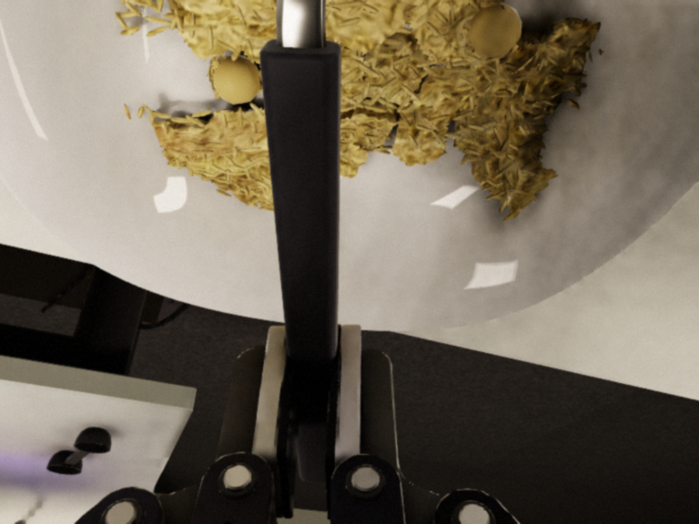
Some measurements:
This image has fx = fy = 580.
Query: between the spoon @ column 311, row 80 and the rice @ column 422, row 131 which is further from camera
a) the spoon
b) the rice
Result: b)
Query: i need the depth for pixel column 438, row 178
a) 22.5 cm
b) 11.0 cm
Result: a)
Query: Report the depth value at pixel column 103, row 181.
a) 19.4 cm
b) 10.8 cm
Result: a)
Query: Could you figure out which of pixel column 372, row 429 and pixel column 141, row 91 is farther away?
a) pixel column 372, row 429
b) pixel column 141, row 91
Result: b)
